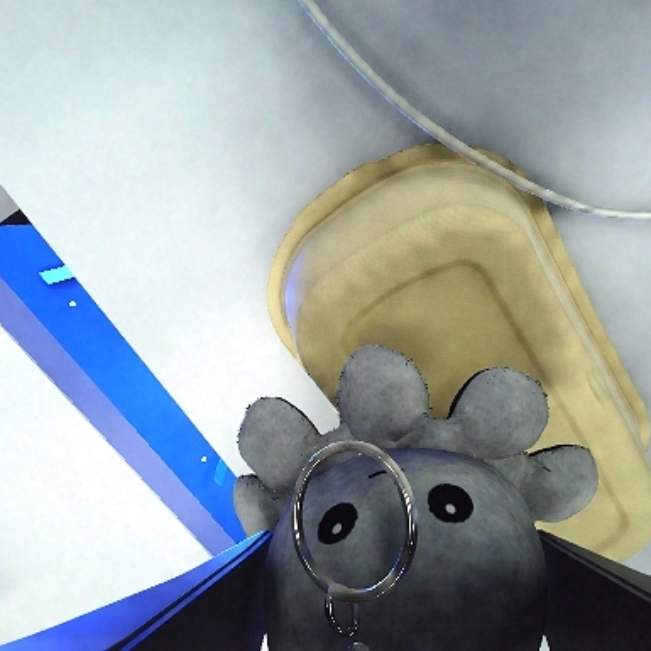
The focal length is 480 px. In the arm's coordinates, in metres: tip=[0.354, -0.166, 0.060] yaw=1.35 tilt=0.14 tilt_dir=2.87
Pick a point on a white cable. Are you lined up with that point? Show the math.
White cable: pixel (320, 19)
Where the gripper would land: (393, 428)
Gap right in the image: about -0.022 m
Gap up in the image: about 0.121 m
Image right, in the arm's axes = (cos(yaw), sin(yaw)) = (cos(1.35), sin(1.35)) = (0.219, 0.976)
Image up, in the arm's axes = (-sin(yaw), cos(yaw)) = (-0.976, 0.219)
Move = gap right * image right + gap up * image up = -0.022 * (0.219, 0.976) + 0.121 * (-0.976, 0.219) = (-0.123, 0.005) m
New position = tip + move = (0.354, -0.166) + (-0.123, 0.005) = (0.231, -0.161) m
Length of the move = sqrt((-0.123)^2 + 0.005^2) = 0.123 m
Lined up (within 0.02 m)? 0.123 >= 0.02, so no
